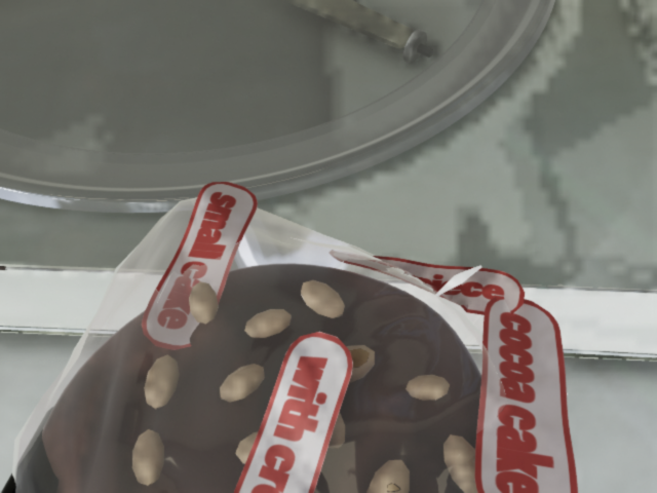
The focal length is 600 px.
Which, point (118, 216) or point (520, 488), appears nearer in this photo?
point (520, 488)

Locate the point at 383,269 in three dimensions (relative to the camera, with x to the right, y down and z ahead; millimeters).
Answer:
(8, 3, 87)

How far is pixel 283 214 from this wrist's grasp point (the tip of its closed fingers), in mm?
86

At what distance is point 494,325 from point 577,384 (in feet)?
0.448

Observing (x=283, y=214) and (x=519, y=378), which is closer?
(x=519, y=378)

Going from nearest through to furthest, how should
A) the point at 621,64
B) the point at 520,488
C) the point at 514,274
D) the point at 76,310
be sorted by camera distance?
the point at 520,488
the point at 514,274
the point at 76,310
the point at 621,64

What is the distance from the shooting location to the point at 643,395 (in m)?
0.198

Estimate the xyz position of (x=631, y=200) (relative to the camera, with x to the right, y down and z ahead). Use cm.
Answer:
(8.8, -1.3, 17.3)

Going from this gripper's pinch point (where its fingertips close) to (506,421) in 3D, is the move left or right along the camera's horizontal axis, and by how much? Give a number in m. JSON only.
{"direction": "right", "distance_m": 0.028}

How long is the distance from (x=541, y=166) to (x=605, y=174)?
0.061 feet

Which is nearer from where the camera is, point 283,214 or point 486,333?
point 486,333

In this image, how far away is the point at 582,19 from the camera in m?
0.217

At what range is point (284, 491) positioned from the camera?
0.066m

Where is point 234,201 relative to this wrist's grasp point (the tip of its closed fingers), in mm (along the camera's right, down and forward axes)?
(-9, -36, 2)

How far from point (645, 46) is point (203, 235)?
0.616 feet

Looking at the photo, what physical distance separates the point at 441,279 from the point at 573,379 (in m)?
0.133

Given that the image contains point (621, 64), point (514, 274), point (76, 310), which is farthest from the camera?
point (621, 64)

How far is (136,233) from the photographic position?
167mm

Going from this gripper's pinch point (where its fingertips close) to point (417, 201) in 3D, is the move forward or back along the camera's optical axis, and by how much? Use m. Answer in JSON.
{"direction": "forward", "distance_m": 0.079}

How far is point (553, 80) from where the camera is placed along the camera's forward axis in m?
0.200

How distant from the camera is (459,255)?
163 mm

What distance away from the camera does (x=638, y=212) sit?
6.72 inches

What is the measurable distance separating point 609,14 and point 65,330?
0.724 ft

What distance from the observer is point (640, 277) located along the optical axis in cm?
15.9

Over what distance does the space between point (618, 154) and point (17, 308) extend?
0.623 ft

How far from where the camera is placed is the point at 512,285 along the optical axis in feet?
0.290

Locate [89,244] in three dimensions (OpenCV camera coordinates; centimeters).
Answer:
(-6.6, 0.0, 16.5)
